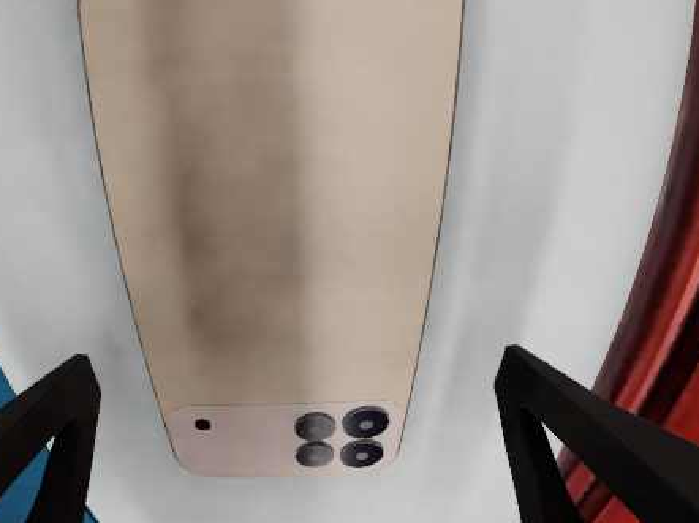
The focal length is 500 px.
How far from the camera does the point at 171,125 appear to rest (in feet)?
0.319

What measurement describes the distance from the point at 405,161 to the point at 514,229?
0.042 metres

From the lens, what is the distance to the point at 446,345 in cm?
15.1

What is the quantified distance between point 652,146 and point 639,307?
2.09 inches

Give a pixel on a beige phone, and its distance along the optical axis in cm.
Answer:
(247, 259), 11.7 cm

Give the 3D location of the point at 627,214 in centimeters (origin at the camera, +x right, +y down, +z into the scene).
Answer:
(8.2, -1.3, 13.3)

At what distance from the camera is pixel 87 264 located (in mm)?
121

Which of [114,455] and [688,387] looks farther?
[114,455]

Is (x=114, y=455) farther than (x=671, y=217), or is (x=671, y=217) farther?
(x=114, y=455)

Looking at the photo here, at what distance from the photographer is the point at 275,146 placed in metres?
0.103

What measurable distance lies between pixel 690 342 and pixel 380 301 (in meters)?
0.104

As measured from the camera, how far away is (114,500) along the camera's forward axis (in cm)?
18.5

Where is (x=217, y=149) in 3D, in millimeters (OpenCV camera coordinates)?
(-28, -24, 101)

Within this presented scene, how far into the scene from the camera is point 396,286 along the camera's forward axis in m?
0.127

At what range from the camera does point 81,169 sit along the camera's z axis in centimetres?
10.7

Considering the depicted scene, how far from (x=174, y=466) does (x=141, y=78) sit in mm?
145

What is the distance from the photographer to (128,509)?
19.0cm
